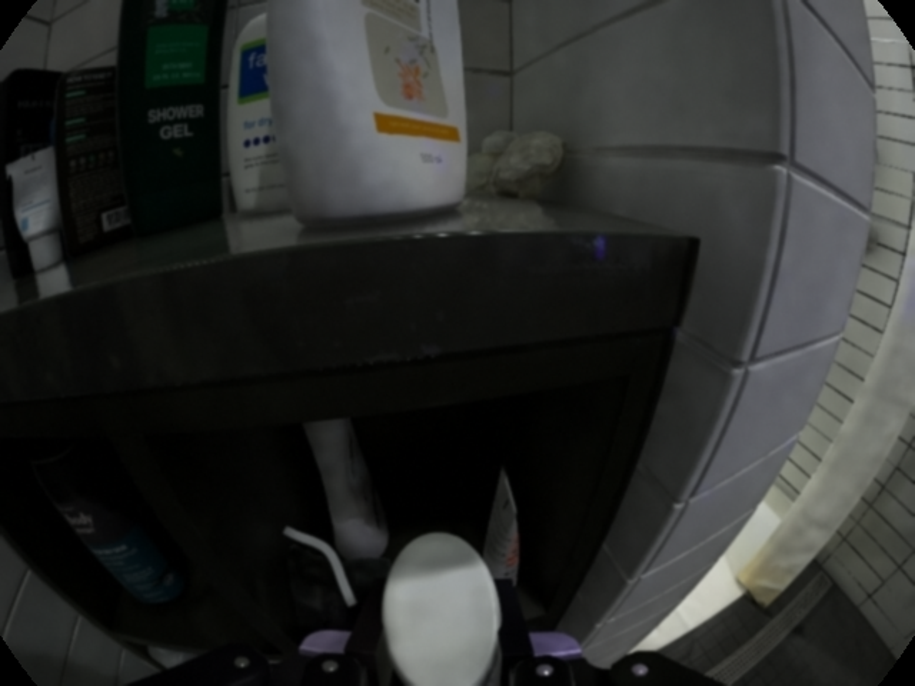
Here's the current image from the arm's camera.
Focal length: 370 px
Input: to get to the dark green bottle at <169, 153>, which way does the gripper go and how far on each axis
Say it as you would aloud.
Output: one hundred eighty-three millimetres left / two hundred nine millimetres up / fifty-six millimetres forward
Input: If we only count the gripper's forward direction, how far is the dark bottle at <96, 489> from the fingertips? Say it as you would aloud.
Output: fifty-nine millimetres
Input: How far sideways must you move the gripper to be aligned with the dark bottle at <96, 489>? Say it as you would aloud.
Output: two hundred forty millimetres left
